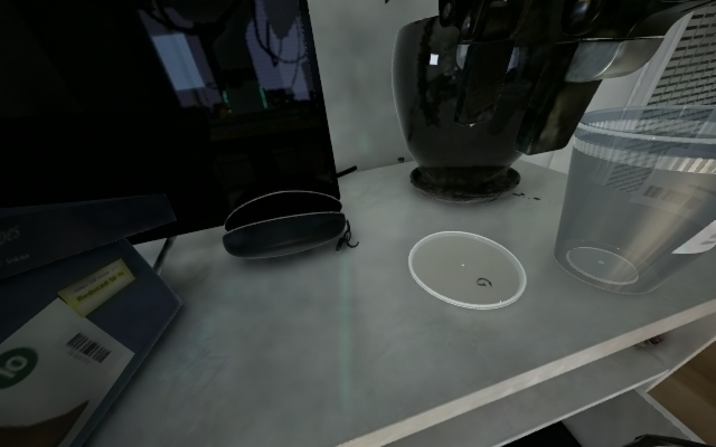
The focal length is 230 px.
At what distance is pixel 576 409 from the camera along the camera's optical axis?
290mm

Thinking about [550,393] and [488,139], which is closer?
[488,139]

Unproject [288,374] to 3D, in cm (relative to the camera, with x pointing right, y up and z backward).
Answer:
(-5.4, -11.6, -17.3)

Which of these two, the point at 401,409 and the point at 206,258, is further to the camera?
the point at 206,258

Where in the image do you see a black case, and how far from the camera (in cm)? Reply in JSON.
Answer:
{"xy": [310, 218], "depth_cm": 26.5}

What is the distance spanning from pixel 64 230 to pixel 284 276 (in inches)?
6.60

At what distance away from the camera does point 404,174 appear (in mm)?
484

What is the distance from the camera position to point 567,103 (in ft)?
0.274

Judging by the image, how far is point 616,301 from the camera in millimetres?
192

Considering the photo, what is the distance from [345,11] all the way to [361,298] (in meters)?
0.533

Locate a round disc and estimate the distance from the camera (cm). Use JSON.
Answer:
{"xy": [499, 278], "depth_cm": 22.5}

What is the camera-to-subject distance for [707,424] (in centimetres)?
54.5

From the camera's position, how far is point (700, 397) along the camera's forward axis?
0.587 meters

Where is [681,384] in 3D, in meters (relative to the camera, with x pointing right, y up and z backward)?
(0.879, -0.439, -0.612)

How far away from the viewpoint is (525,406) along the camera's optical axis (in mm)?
299

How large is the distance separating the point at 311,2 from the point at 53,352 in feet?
1.879

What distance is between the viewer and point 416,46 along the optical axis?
0.264 m

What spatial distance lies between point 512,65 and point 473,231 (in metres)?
0.184

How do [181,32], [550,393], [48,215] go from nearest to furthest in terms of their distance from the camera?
[48,215]
[181,32]
[550,393]
